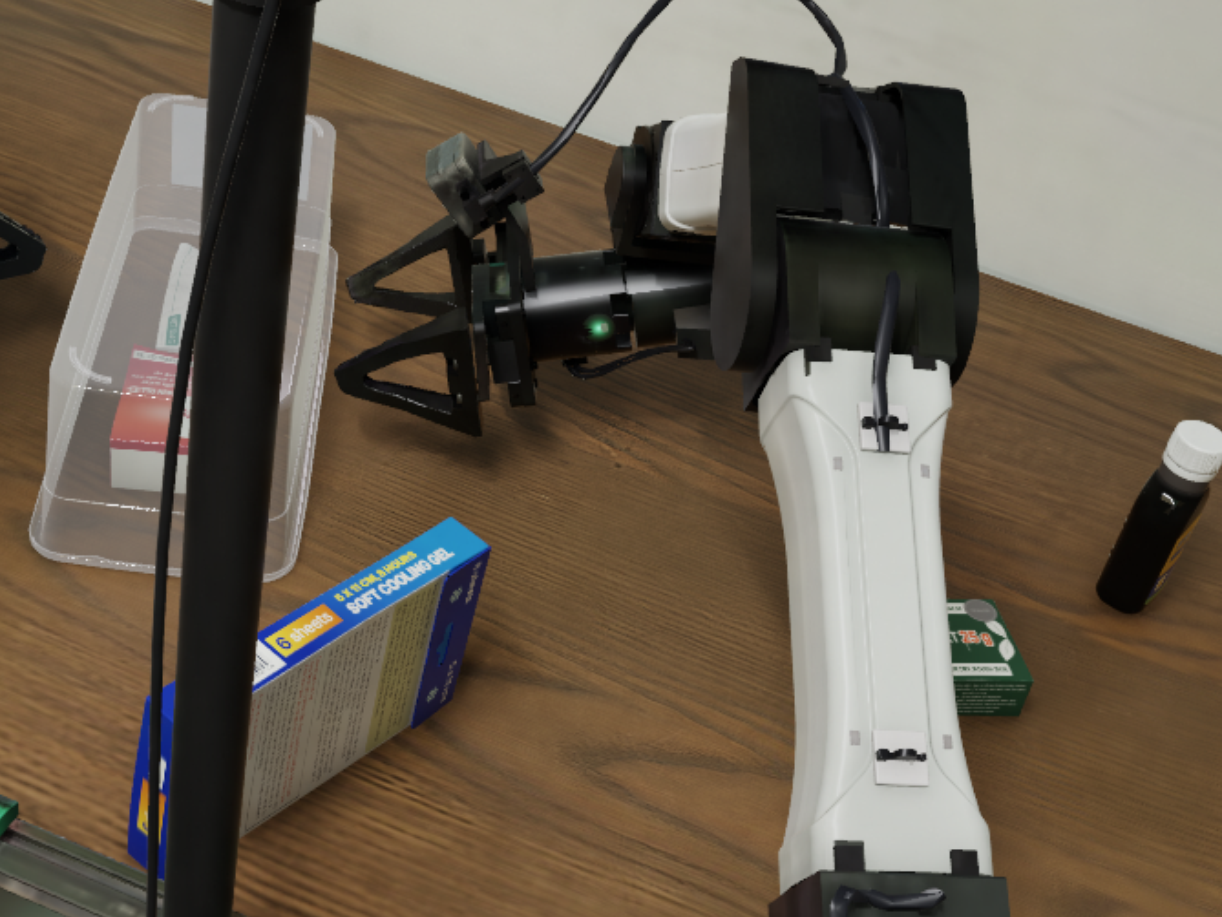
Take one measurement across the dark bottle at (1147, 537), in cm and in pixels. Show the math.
Physical size ≈ 3.6 cm
Edge pixels: (1123, 525), (1179, 553)
Apparent size = √((1179 - 1123)² + (553 - 525)²) = 63 px
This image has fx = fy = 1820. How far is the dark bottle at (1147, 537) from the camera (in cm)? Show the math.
Depth = focal length · physical size / apparent size = 1820 · 3.6 / 63 = 104.0 cm
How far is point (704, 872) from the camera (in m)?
0.819
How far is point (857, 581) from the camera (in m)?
0.640
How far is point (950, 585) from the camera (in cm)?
101.1
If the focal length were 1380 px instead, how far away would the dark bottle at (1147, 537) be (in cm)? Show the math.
Depth = focal length · physical size / apparent size = 1380 · 3.6 / 63 = 78.9 cm
